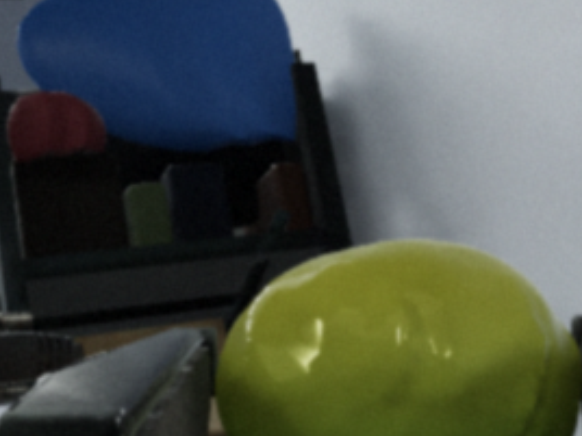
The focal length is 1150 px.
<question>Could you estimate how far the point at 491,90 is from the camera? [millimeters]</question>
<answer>1399 mm.</answer>
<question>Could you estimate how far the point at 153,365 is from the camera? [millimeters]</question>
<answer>76 mm.</answer>
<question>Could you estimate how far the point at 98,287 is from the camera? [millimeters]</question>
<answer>1666 mm.</answer>
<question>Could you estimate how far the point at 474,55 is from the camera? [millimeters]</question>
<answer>1429 mm.</answer>
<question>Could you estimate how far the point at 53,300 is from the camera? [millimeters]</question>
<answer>1693 mm.</answer>
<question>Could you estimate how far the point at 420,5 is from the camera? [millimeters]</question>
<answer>1551 mm.</answer>
